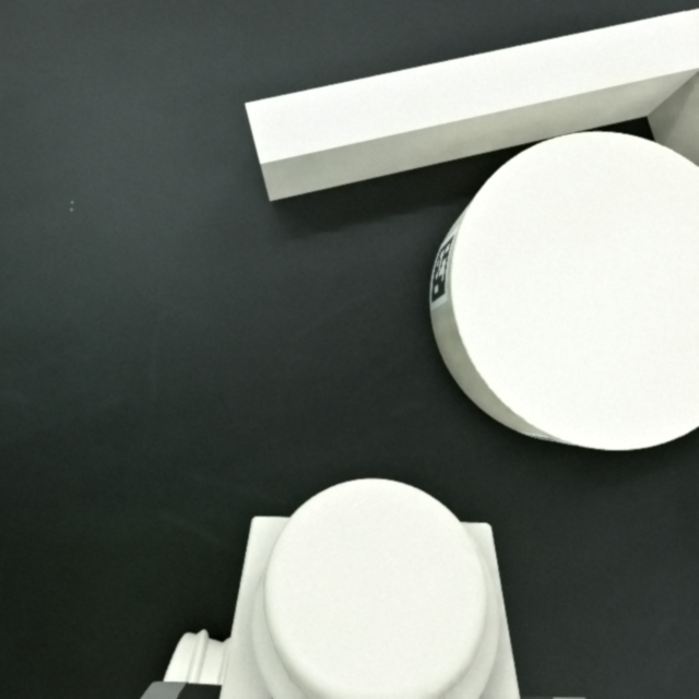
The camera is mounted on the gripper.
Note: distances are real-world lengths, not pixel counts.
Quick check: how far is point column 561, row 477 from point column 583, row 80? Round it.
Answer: approximately 13 cm
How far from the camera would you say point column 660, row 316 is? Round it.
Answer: approximately 15 cm
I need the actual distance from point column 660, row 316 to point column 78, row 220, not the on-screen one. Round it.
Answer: approximately 20 cm
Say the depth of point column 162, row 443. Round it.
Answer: approximately 17 cm
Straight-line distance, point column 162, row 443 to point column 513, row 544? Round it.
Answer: approximately 13 cm
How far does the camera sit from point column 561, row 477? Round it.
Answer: approximately 18 cm
